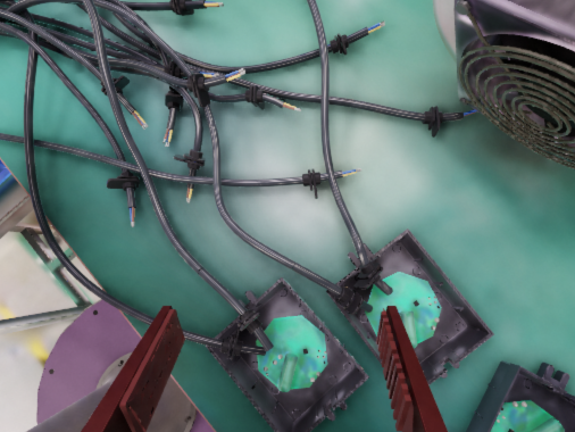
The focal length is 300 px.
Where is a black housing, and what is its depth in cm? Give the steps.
Location: (316, 366)
Edge pixels: (244, 393), (326, 326)
Size in the image = sqrt((326 - 244)**2 + (393 - 326)**2) = 106 px
Physical size ~ 7.4 cm
Depth = focal length * physical size / size in the image = 300 * 7.4 / 106 = 20.9 cm
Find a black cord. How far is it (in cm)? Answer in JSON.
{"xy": [78, 276], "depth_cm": 23.8}
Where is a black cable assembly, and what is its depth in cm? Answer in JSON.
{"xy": [433, 119], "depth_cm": 23.4}
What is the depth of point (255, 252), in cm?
24.3
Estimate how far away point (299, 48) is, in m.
0.257
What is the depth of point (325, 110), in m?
0.226
